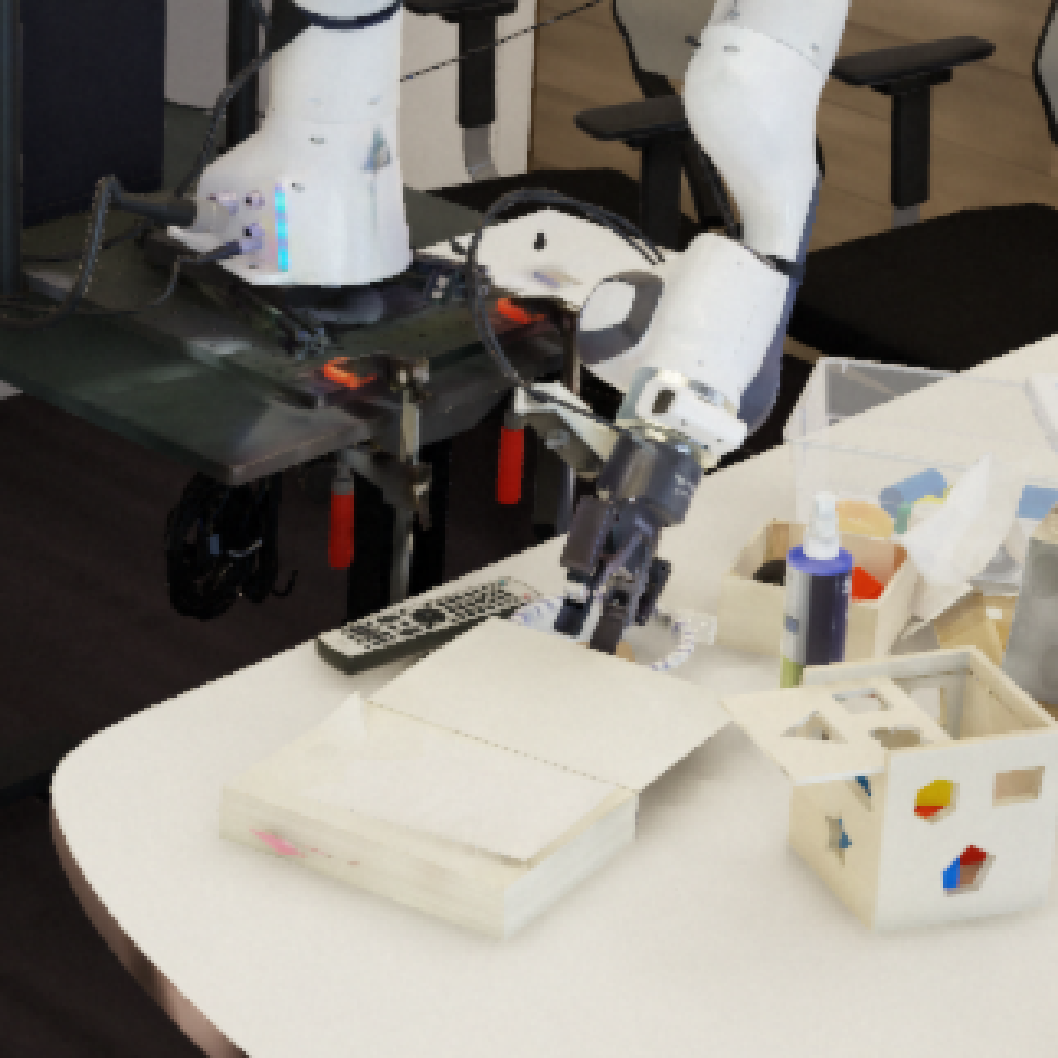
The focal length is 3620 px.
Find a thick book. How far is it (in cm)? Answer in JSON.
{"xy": [601, 692], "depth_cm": 277.9}
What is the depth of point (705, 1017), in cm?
243.9
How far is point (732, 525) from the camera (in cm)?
316.5
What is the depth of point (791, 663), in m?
2.81
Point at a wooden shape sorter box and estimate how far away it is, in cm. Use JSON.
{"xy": [1017, 745], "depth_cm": 251.7}
